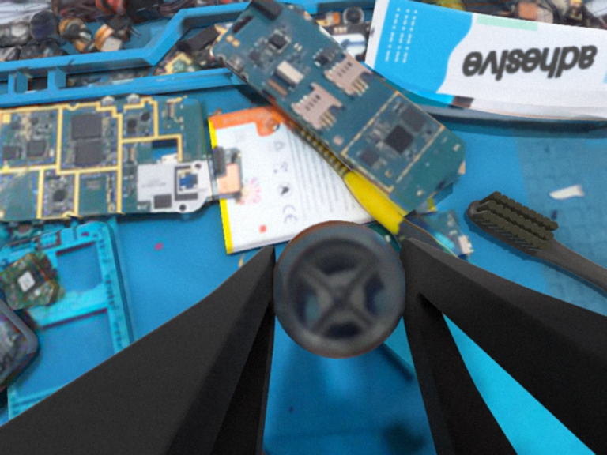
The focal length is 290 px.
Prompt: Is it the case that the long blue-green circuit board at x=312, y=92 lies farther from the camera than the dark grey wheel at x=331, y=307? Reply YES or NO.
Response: YES

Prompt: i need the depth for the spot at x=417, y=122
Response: The depth is 12.4 centimetres.

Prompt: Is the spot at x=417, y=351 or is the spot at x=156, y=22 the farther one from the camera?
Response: The more distant is the spot at x=156, y=22.

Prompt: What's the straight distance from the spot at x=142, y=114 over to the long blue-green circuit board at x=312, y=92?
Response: My estimate is 8.3 centimetres.

